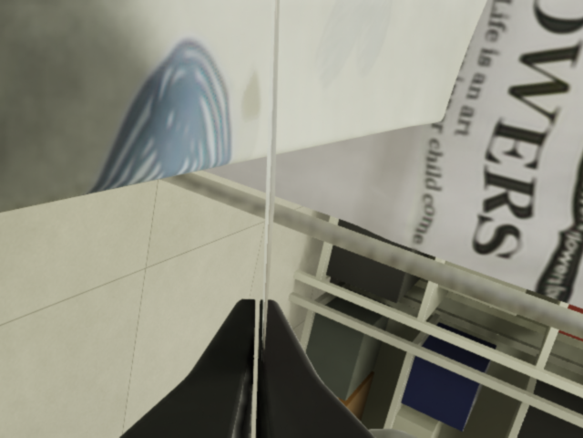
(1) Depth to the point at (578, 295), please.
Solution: 0.492m
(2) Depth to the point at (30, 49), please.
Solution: 0.139m
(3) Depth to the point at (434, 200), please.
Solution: 0.533m
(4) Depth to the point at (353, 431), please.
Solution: 0.069m
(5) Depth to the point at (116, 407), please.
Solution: 1.596m
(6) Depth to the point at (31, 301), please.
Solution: 1.199m
